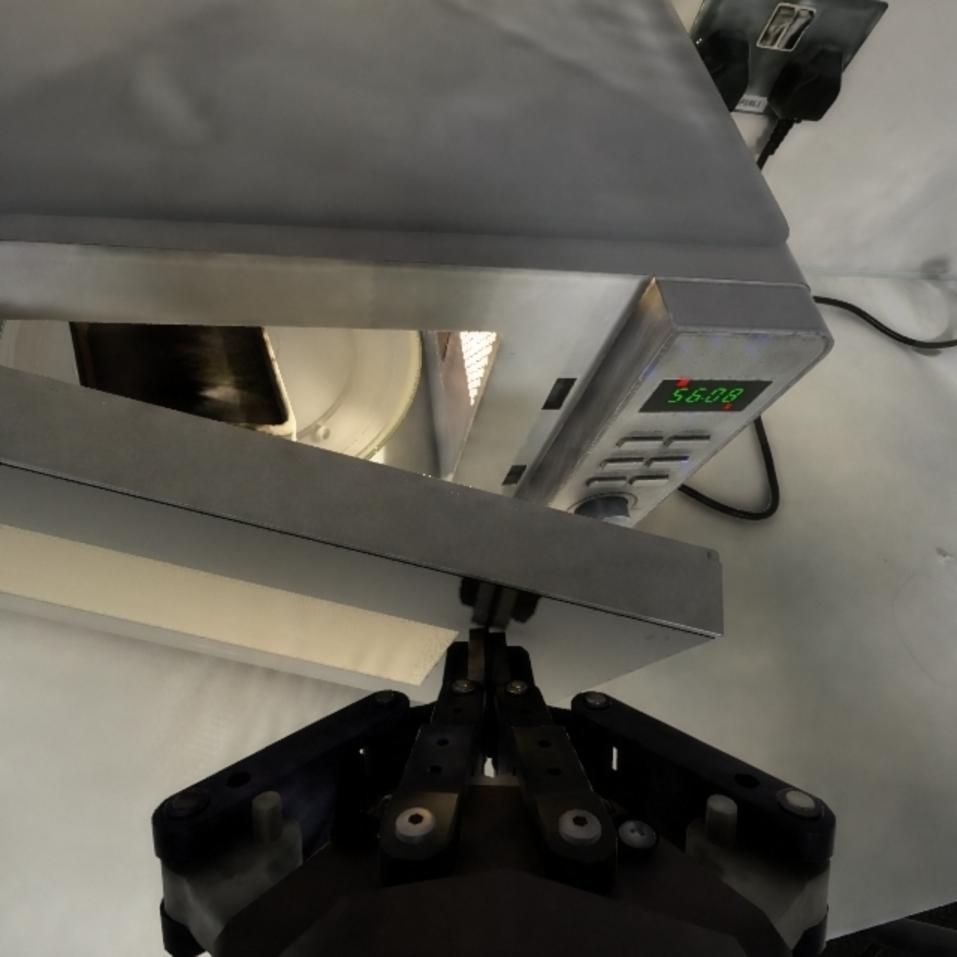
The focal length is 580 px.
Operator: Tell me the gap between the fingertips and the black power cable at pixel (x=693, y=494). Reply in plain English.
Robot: The separation between the fingertips and the black power cable at pixel (x=693, y=494) measures 13.6 in.
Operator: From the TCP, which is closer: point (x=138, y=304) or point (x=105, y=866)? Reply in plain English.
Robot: Between point (x=138, y=304) and point (x=105, y=866), the closer to the fingers is point (x=138, y=304).
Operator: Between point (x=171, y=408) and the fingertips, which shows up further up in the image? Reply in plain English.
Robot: In the image, point (x=171, y=408) appears further up.
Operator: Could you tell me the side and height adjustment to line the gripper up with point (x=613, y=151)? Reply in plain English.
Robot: Centering the claw on point (x=613, y=151) means moving it 2.2 in right and 7.6 in up.
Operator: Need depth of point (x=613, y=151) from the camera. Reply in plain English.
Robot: The range from the camera to point (x=613, y=151) is 10.1 in.
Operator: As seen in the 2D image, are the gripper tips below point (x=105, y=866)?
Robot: No.
